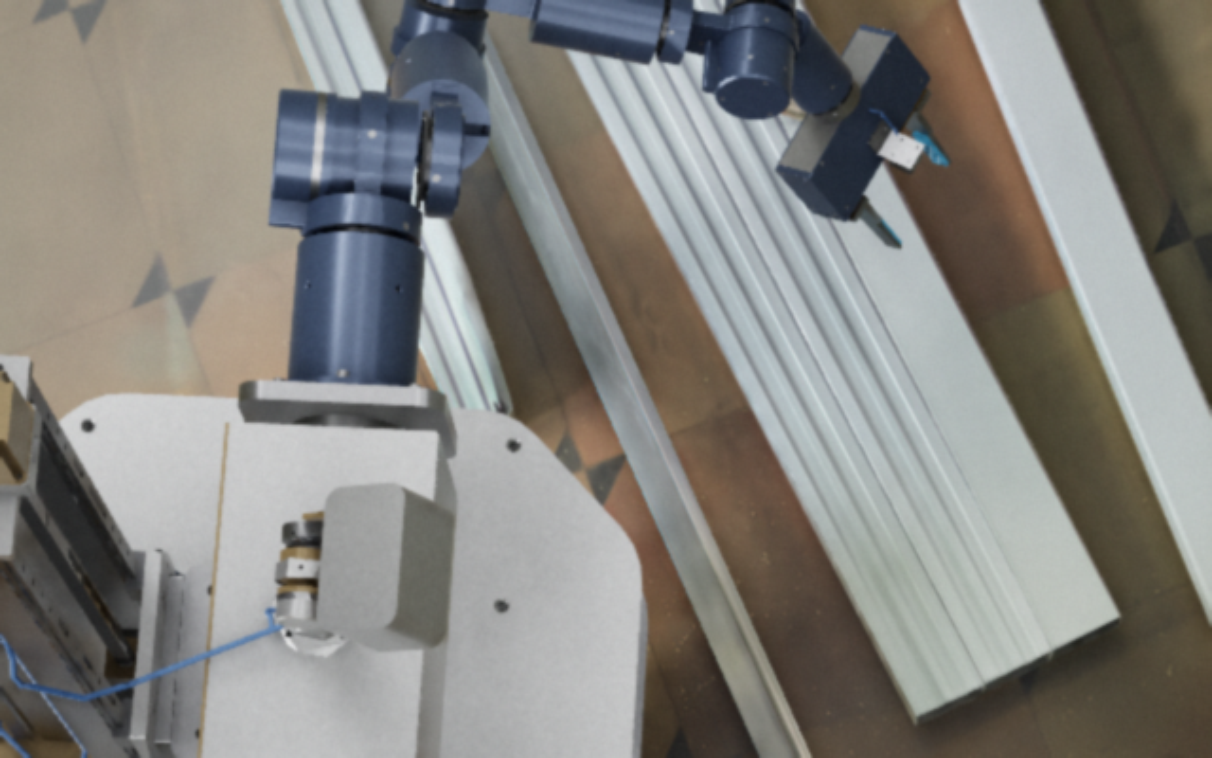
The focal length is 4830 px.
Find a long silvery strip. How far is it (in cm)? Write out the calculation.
Pixel: (680, 501)
Edge pixels: (607, 411), (649, 392)
Span in pixels = √((649 - 607)² + (411 - 392)²) = 46 px
True span ≈ 4.2 cm
Depth = focal length · true span / span in pixels = 4830 · 4.2 / 46 = 441.0 cm
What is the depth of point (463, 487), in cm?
408.5
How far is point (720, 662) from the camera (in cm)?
442.8
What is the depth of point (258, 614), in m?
3.678
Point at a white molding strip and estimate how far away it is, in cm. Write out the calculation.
Pixel: (1031, 93)
Edge pixels: (1081, 315), (1156, 284)
Span in pixels = √((1156 - 1081)² + (315 - 284)²) = 81 px
True span ≈ 7.8 cm
Depth = focal length · true span / span in pixels = 4830 · 7.8 / 81 = 465.1 cm
